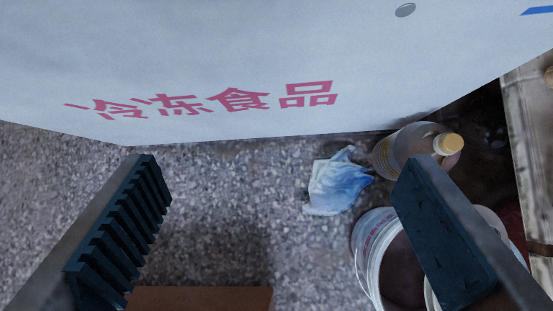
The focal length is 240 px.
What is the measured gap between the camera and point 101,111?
0.506 metres

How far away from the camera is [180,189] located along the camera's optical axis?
3.036ft

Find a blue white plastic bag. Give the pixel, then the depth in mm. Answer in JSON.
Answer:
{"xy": [328, 198], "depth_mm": 834}

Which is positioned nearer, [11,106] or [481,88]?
[11,106]

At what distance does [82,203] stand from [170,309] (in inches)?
24.21

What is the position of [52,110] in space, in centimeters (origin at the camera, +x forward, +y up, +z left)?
(48.9, 9.3, 46.5)

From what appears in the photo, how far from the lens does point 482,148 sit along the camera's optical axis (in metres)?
0.660

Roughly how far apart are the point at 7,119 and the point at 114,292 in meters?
0.742

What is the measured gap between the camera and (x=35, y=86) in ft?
1.241

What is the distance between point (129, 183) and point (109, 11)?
0.244m

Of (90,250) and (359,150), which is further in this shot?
(359,150)

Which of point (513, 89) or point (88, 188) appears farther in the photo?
point (88, 188)

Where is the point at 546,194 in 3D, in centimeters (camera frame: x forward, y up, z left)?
(41.5, -6.9, -47.5)

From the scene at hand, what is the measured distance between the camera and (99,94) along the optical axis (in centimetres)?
42.0

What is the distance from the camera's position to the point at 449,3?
236 mm

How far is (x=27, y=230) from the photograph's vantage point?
3.191 feet

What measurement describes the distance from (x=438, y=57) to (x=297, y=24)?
0.229m

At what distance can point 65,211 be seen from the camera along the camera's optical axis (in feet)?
3.166
